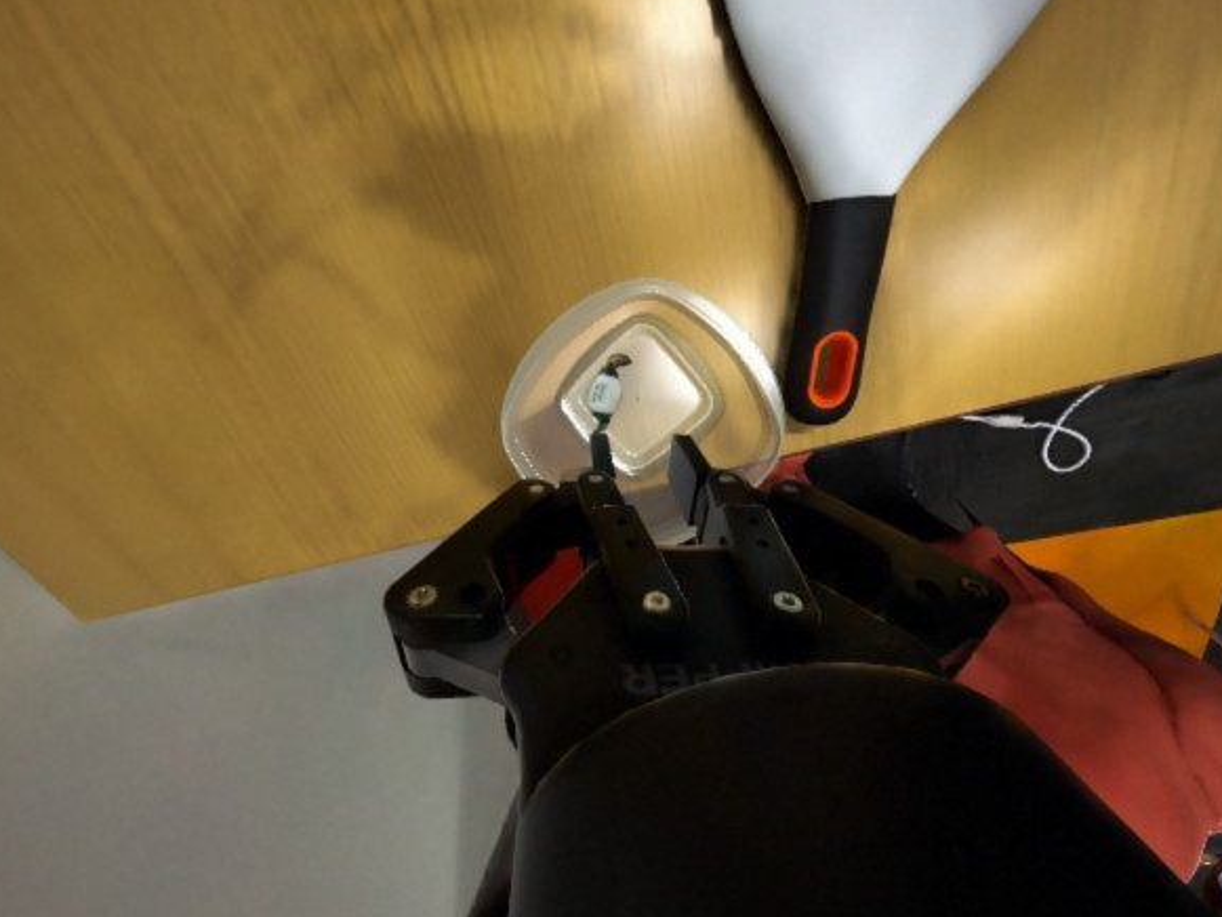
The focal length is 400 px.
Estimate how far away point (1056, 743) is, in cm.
25.4
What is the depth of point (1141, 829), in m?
0.225
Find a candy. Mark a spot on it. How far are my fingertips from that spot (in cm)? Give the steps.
Where the fingertips would meet: pixel (638, 453), depth ≈ 17.4 cm
Candy: pixel (602, 400), depth ≈ 23.4 cm
Forward = object depth − fingertip depth = 23.4 − 17.4 = 6.0 cm
Right of the fingertips ≈ -1.3 cm
Down from the fingertips ≈ -3.5 cm
Distance = √(forward² + right² + down²) = √(6.0² + (-1.3)² + (-3.5)²) = 7.1 cm
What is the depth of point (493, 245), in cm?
22.1
